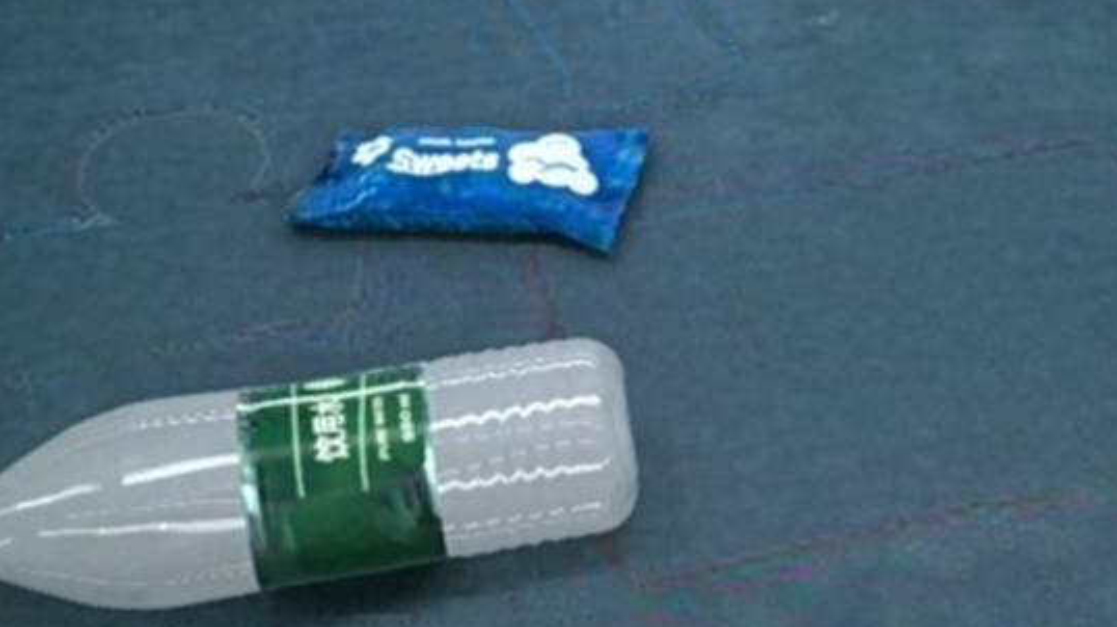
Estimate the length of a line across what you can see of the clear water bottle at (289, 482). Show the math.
Real span ≈ 6.1 cm
Opposite edges: (275, 386), (304, 583)
Span in the image = sqrt((304 - 275)^2 + (583 - 386)^2) = 199 px
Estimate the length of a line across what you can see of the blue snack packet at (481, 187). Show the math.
Real span ≈ 12.5 cm
Opposite edges: (307, 185), (630, 190)
Span in the image = sqrt((630 - 307)^2 + (190 - 185)^2) = 323 px
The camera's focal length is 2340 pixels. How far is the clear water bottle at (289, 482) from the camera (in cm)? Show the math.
Depth = focal length * real span / span in the image = 2340 * 6.1 / 199 = 71.7 cm
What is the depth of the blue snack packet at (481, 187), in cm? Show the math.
Depth = focal length * real span / span in the image = 2340 * 12.5 / 323 = 90.6 cm
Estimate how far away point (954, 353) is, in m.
0.837
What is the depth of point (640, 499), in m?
0.782
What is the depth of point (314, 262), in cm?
87.3
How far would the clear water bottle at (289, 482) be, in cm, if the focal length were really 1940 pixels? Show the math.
Depth = focal length * real span / span in the image = 1940 * 6.1 / 199 = 59.5 cm
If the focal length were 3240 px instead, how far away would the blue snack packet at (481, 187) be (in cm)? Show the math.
Depth = focal length * real span / span in the image = 3240 * 12.5 / 323 = 125.4 cm
